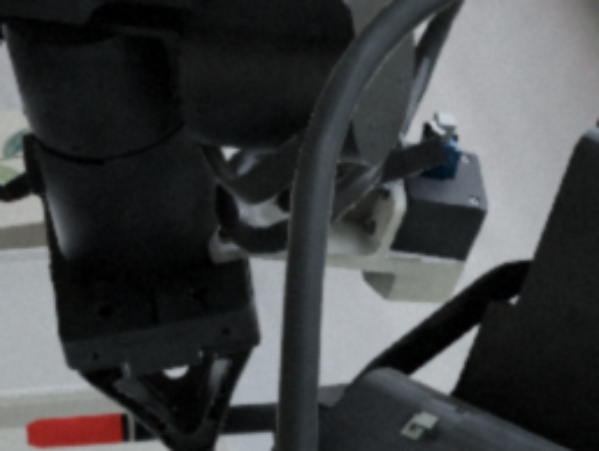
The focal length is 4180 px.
So how far away from us is the spot at pixel (121, 382) in this picture, in cm? A rough figure will do. Spell it out. One hundred forty-two centimetres
How far is the spot at pixel (140, 263) from me, looking through this camera, in cm? A rough figure will do. Spell it out. One hundred thirty-seven centimetres
How far does the spot at pixel (335, 201) lie from the point of view of this shot, in cm? A rough figure will do. Spell it out. One hundred thirty-six centimetres
Report the point-to-point distance between the spot at pixel (291, 142) and the spot at pixel (103, 163). In cm, please. A rough figure will do. Spell it out. Eight centimetres
I'd like the distance from the camera to the spot at pixel (231, 310). In cm, please. A rough figure will do. Spell it out. One hundred thirty-six centimetres
please estimate depth for the spot at pixel (291, 142)
In cm, please. A rough figure will do. Spell it out. One hundred twenty-nine centimetres
